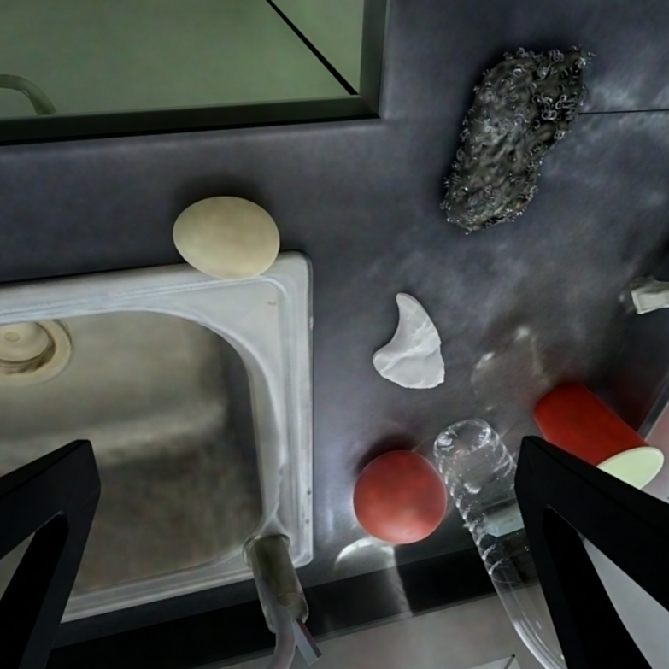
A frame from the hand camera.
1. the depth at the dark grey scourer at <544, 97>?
27.1 centimetres
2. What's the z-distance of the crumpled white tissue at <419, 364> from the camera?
39.3 centimetres
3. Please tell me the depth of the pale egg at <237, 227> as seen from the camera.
26.2 centimetres
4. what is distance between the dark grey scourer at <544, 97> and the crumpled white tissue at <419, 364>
19.3 centimetres
